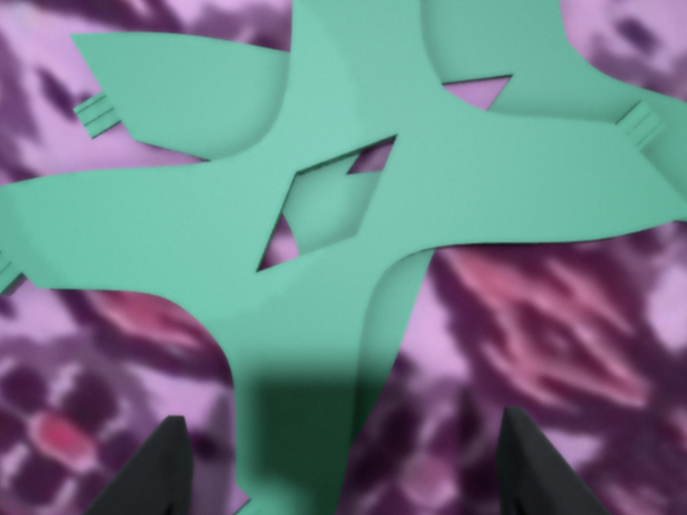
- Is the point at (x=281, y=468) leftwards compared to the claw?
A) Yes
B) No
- A
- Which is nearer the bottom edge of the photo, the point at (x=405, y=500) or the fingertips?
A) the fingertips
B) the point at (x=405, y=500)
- B
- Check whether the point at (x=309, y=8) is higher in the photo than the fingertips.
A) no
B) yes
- B
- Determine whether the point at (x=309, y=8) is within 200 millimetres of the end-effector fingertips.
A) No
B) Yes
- B
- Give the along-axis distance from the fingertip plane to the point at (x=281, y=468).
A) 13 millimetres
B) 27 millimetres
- B
